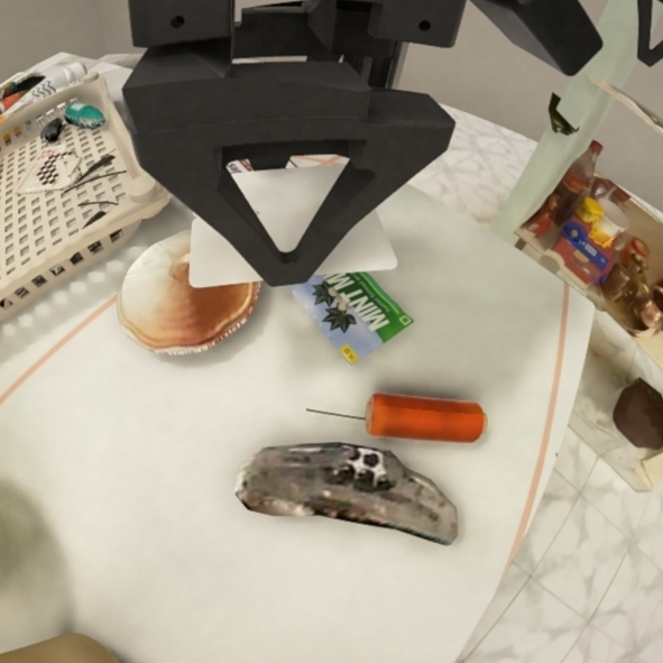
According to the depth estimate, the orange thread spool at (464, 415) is 15.6 centimeters from the camera.
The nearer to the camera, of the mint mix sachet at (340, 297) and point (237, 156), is point (237, 156).
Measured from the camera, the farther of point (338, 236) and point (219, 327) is point (219, 327).
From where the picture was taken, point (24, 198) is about 22.3 centimeters away.
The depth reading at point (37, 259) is 15.3 centimeters.
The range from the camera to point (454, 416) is 15.5 centimeters.
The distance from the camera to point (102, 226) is 16.8 centimeters.
